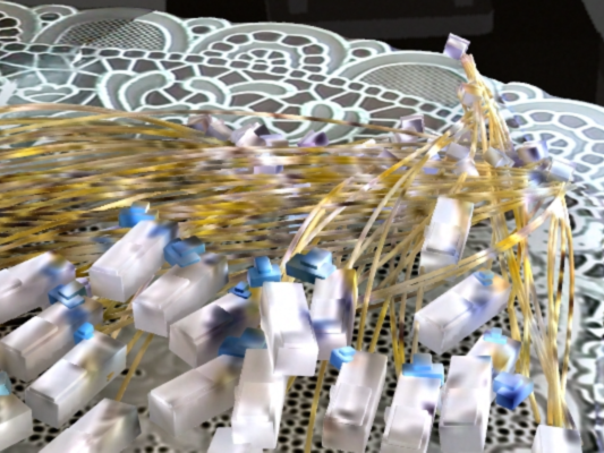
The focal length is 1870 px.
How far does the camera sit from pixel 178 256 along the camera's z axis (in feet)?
1.63

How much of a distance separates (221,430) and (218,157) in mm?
136

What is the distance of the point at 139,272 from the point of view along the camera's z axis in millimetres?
491

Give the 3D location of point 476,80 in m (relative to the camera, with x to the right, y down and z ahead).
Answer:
(0.058, -0.048, 0.618)

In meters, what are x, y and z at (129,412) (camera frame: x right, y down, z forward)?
(-0.043, 0.046, 0.463)

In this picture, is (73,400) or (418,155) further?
(418,155)

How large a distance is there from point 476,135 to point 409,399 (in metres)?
0.15

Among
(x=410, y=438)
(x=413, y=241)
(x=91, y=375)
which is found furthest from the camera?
(x=413, y=241)

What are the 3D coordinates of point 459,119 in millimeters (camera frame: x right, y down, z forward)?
(50, -34, 590)

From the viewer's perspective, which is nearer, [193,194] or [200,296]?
[200,296]

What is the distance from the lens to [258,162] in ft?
1.84

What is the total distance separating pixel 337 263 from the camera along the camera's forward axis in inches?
20.70

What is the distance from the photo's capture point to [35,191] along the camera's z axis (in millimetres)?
545

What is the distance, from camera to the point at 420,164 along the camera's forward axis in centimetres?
55.7

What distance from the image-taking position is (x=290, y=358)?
45.7 cm

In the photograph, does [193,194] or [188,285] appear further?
[193,194]

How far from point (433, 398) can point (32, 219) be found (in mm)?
141

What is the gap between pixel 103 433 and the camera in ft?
1.50

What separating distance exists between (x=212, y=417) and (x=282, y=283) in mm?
41

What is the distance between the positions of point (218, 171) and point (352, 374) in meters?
0.13

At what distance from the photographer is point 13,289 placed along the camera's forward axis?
19.38 inches

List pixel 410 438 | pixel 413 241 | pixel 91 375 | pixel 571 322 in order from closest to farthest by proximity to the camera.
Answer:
pixel 410 438
pixel 91 375
pixel 571 322
pixel 413 241

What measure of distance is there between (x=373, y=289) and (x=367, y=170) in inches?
2.61
